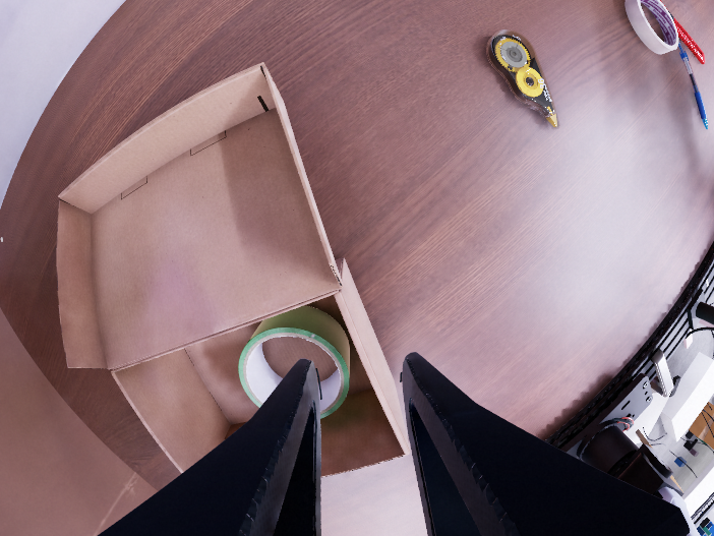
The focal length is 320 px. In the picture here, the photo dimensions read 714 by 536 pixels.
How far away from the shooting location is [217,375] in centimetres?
28.9

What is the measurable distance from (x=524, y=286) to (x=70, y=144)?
50.6 cm

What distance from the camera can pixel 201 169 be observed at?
0.19m

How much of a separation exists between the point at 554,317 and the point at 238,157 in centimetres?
32.2

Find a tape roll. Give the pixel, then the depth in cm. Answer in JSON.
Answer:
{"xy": [638, 32], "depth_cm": 20.2}

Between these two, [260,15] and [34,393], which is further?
[34,393]

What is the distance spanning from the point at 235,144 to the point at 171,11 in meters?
0.21

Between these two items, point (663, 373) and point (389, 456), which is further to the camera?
point (663, 373)

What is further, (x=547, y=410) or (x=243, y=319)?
(x=547, y=410)

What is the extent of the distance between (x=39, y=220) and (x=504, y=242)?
0.53 m

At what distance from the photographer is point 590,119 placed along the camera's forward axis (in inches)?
9.35

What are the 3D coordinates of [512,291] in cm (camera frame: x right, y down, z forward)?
(14.6, 2.2, 27.5)

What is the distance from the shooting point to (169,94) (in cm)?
23.0

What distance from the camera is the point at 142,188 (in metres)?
0.20

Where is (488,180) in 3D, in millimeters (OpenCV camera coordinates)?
(114, -76, 253)

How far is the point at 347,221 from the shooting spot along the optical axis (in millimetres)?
260

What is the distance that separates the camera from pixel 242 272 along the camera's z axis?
177 millimetres

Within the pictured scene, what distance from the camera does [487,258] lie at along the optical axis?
0.880ft
